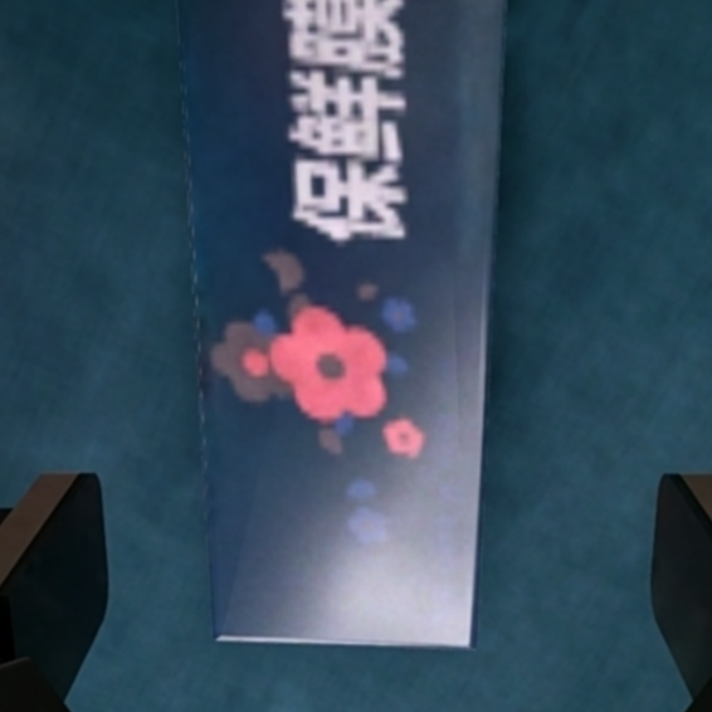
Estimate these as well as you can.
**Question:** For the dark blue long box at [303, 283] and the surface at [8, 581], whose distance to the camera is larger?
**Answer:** the dark blue long box at [303, 283]

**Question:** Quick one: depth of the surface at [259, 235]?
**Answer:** 19 centimetres

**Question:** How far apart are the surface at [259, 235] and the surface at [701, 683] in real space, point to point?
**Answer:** 10 centimetres

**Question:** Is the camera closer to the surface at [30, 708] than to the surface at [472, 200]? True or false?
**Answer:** true

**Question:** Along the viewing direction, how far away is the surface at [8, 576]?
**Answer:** 12 centimetres

